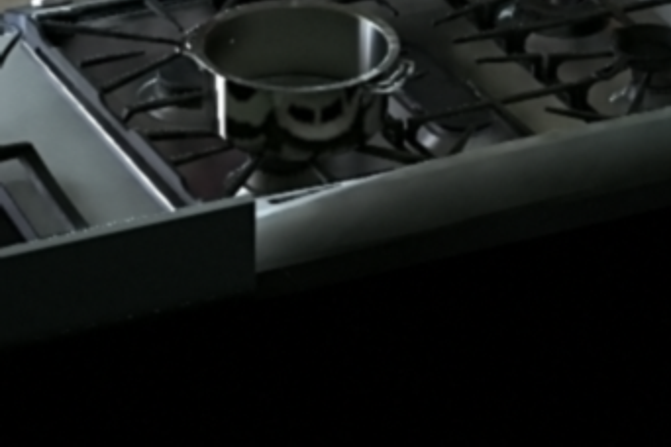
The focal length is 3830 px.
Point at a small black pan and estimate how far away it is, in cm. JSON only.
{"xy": [652, 46], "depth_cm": 437.8}
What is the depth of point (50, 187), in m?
4.08
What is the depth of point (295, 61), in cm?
427.1
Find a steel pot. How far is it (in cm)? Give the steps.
Location: (303, 87)
Edges: (204, 115), (397, 35)
Span in pixels = sqrt((397 - 204)^2 + (115 - 35)^2) = 209 px
Actual span ≈ 22.8 cm
Distance from the camera = focal length * actual span / span in pixels = 3830 * 22.8 / 209 = 417.8 cm
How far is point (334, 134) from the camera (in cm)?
409.7
